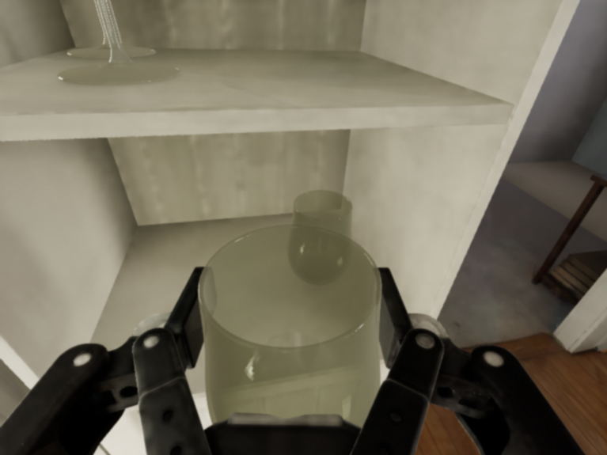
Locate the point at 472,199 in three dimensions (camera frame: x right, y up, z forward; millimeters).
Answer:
(129, 22, 234)

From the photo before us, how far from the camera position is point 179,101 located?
0.170 m

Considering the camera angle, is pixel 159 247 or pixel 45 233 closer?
pixel 45 233

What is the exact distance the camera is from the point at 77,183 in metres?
0.330

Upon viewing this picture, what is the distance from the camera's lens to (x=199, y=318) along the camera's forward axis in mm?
121

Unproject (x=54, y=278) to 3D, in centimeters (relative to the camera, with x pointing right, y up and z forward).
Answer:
(-22.5, -4.6, 27.7)

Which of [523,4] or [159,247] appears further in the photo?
[159,247]

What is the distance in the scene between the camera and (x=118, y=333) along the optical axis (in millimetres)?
336

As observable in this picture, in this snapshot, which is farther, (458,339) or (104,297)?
(458,339)

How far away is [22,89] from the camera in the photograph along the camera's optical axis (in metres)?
0.182

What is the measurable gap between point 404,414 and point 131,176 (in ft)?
1.588

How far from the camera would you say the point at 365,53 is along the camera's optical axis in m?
0.393

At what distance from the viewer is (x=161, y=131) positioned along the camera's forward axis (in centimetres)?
15.8

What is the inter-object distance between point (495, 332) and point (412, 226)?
1352 mm

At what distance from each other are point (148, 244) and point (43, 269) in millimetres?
196

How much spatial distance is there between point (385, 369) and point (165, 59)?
40.2 cm

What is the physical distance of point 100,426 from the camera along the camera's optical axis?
0.318 feet

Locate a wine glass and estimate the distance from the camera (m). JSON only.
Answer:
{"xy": [136, 72], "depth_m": 0.216}
